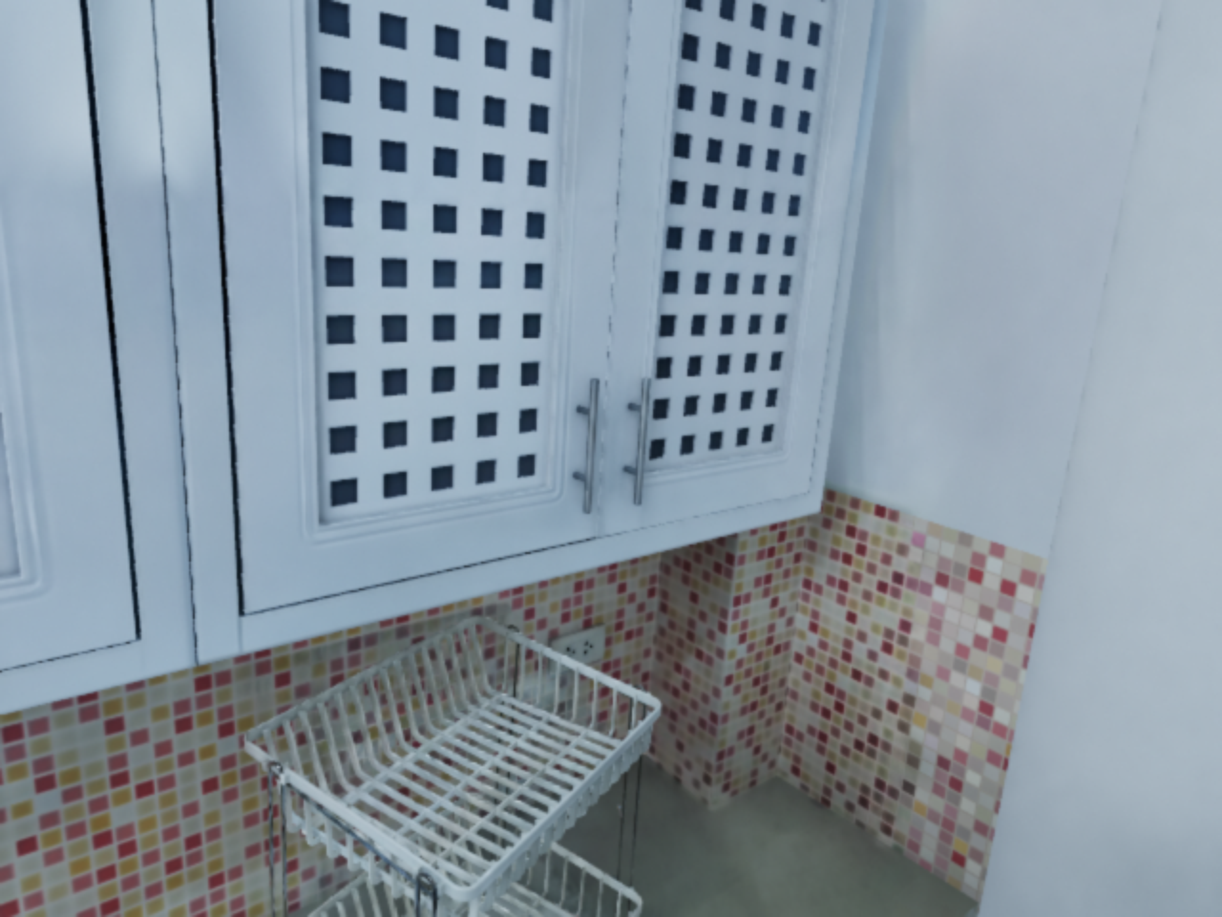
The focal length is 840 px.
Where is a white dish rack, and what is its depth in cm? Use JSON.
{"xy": [623, 751], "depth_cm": 98.7}
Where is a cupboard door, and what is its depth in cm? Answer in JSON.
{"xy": [703, 182], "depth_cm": 98.0}
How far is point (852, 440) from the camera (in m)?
1.403
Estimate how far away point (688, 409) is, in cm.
106.2
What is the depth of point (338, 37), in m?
0.693
